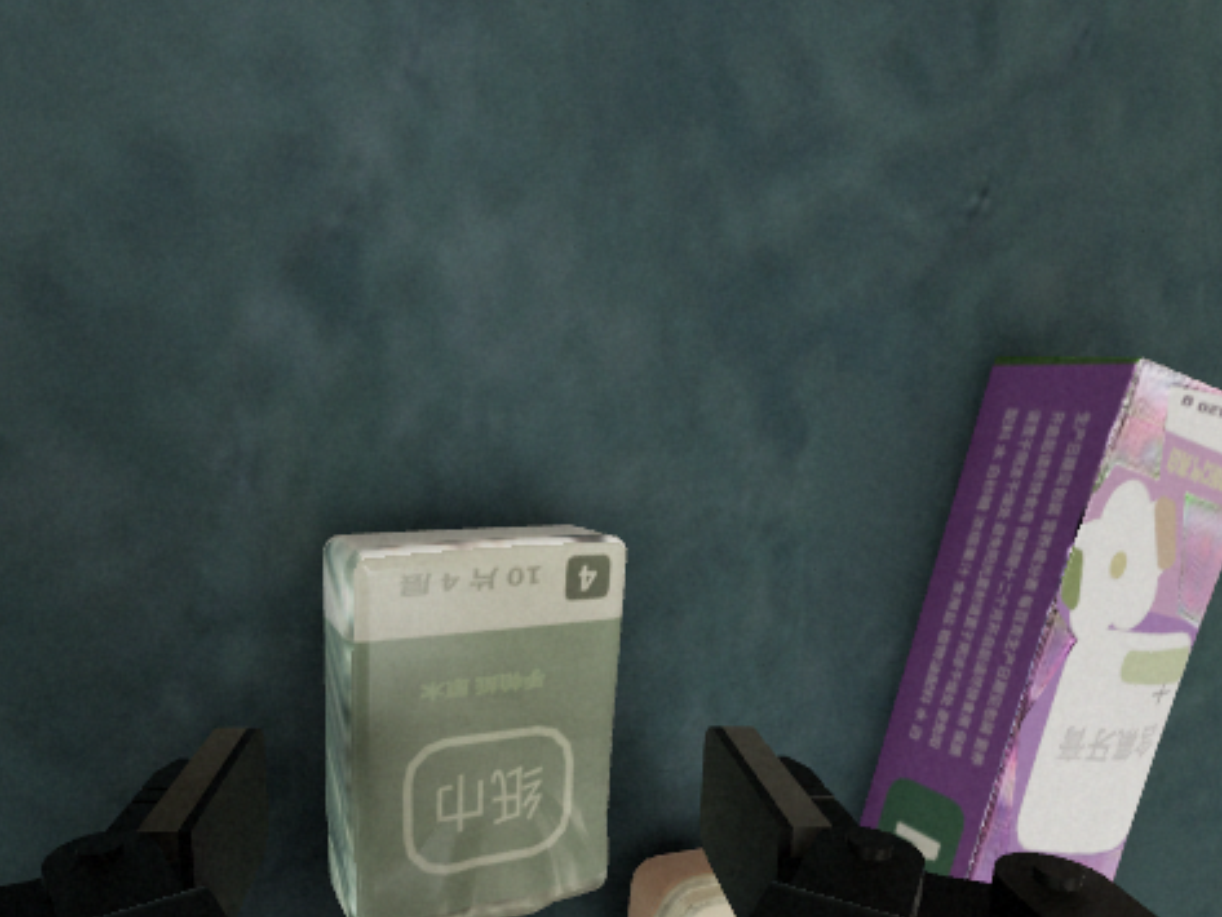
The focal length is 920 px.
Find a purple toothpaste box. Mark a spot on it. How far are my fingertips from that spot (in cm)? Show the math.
Where the fingertips would meet: at (485, 779), depth: about 15.2 cm
Purple toothpaste box: at (1042, 706), depth: about 20.8 cm
Forward = object depth - fingertip depth = 20.8 - 15.2 = 5.6 cm
Right of the fingertips: about 12.5 cm
Down from the fingertips: about -0.4 cm
Straight-line distance = sqrt(forward^2 + right^2 + down^2) = sqrt(5.6^2 + 12.5^2 + (-0.4)^2) = 13.7 cm
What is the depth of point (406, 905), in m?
0.166
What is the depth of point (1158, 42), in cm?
22.2
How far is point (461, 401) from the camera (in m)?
0.175
